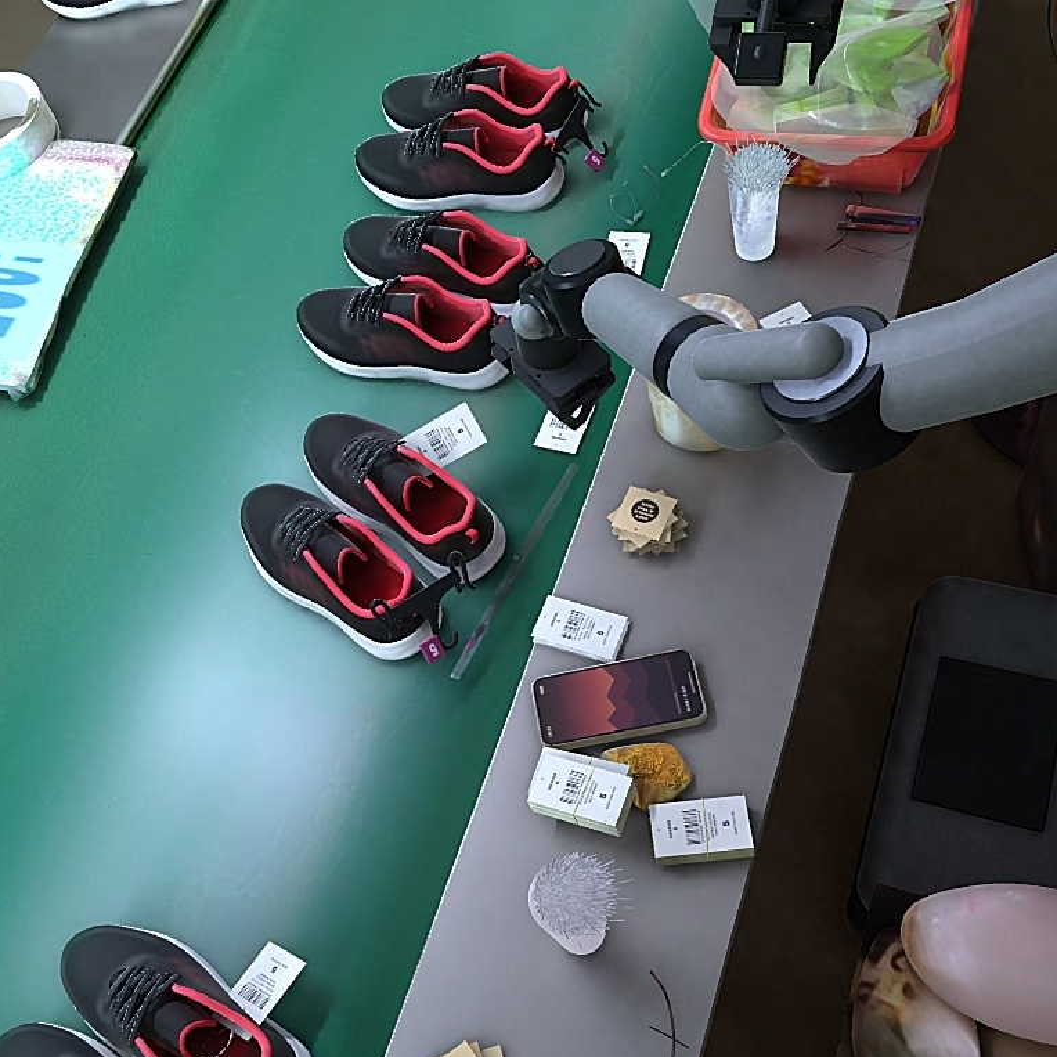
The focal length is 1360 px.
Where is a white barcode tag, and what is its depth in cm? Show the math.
Location: (584, 621)
Endpoints: (539, 615), (619, 638)
Apparent size = √((619 - 539)² + (638 - 615)²) = 83 px
Physical size ≈ 8.0 cm
Distance from the camera = focal length × physical size / apparent size = 1360 × 8.0 / 83 = 131.1 cm
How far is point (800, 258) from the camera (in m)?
1.456
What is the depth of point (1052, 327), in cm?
73.6
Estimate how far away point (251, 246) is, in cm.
169.9
